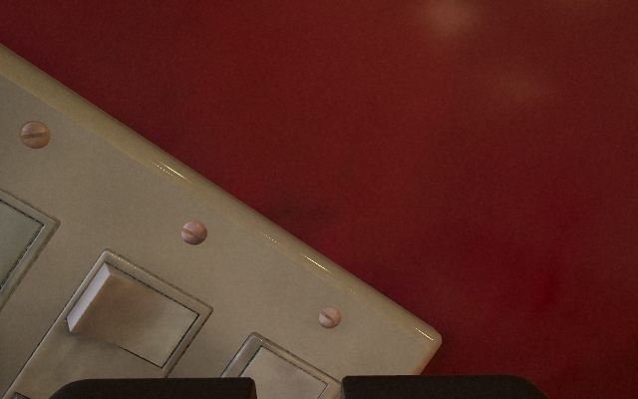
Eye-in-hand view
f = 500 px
(1) Straight-line distance, point x=298, y=275 to the light switch located at x=74, y=358, in mm?
Solution: 63
(2) In three-dimensional space, how far apart are point x=154, y=224 and point x=507, y=45, in mm?
Solution: 118
(3) what depth is the light switch located at x=74, y=358 at
Use mm.
Solution: 133
(4) From point x=126, y=64, how far is point x=138, y=281, in mm?
Solution: 58
(5) How far into the scene is point x=541, y=340, counting from the camera, in mm?
Solution: 177
(6) What's the extra depth of point x=421, y=199 beyond point x=138, y=281, in mm?
Solution: 24
(7) Which is farther from the spot the photo was taken from, point x=507, y=45 or point x=154, y=224?
Solution: point x=507, y=45
(8) Could you tell me how far apart point x=421, y=199 and point x=541, y=340 really are, in mm?
Solution: 71
